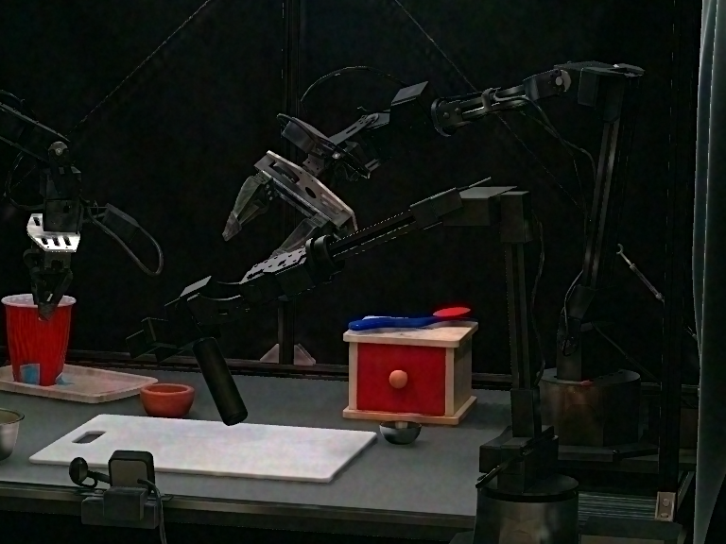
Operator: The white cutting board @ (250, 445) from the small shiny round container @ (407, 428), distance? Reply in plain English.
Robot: distance from the white cutting board @ (250, 445) to the small shiny round container @ (407, 428) is roughly 0.7 ft
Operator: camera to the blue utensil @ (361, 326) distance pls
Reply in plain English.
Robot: The photo places the blue utensil @ (361, 326) at a depth of 12.0 ft.
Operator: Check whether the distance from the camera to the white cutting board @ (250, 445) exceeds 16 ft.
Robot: No.
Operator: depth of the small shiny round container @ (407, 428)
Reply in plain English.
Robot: The small shiny round container @ (407, 428) appears at a camera distance of 11.6 ft.
